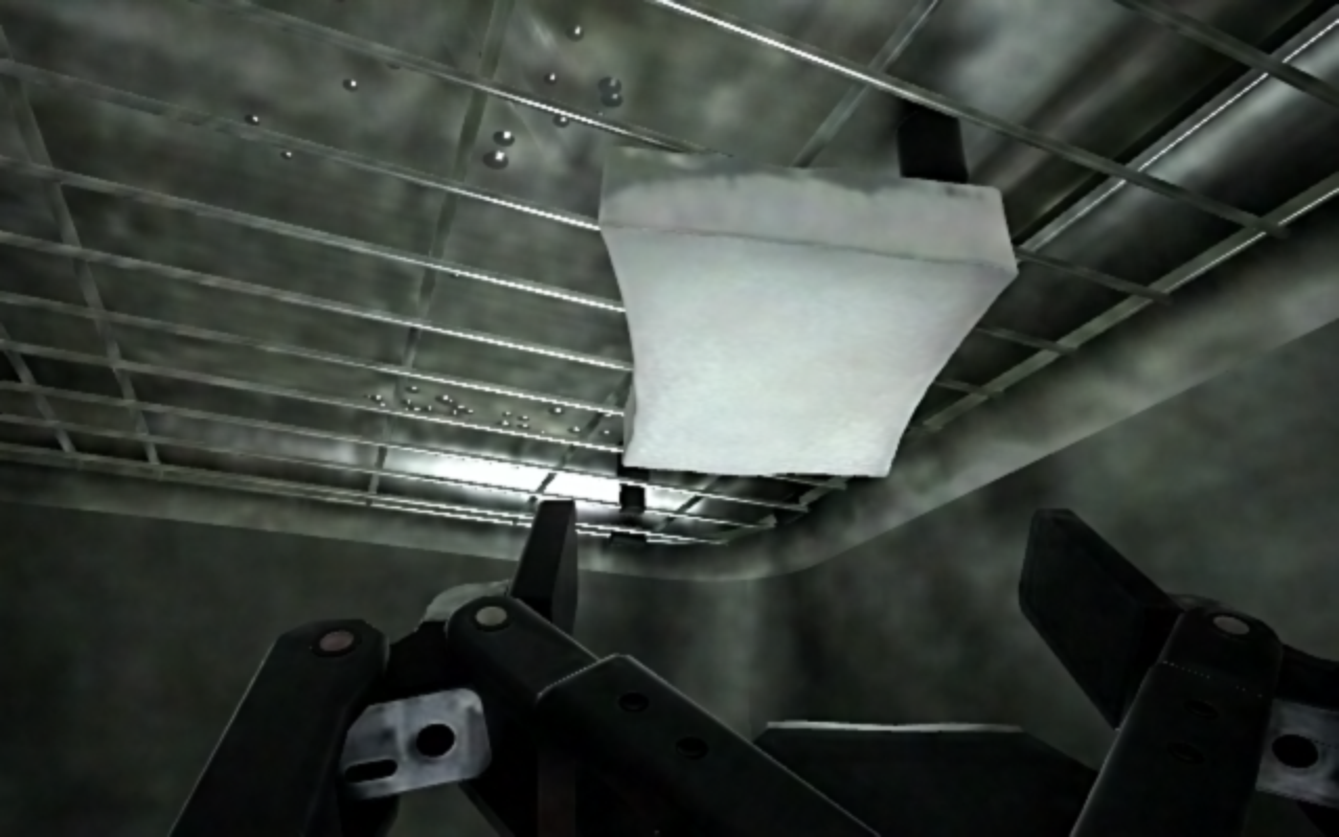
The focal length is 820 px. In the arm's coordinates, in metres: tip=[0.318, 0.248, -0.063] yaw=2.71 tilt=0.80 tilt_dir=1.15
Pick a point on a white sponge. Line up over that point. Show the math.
White sponge: at (752, 329)
Spot straight below the gripper: (783, 376)
Offset right in the image ≈ -0.009 m
Offset up in the image ≈ 0.019 m
Image right, in the arm's axes = (cos(yaw), sin(yaw)) = (cos(2.71), sin(2.71)) = (-0.908, 0.418)
Image up, in the arm's axes = (-sin(yaw), cos(yaw)) = (-0.418, -0.908)
Move = offset right × image right + offset up × image up = -0.009 × (-0.908, 0.418) + 0.019 × (-0.418, -0.908) = (0.000, -0.021) m
Goal = tip + move = (0.318, 0.248) + (0.000, -0.021) = (0.318, 0.227) m
Length of the move = √(0.000² + (-0.021)²) = 0.021 m
Lined up to begin with (within 0.02 m)? 0.021 ≥ 0.02, so no
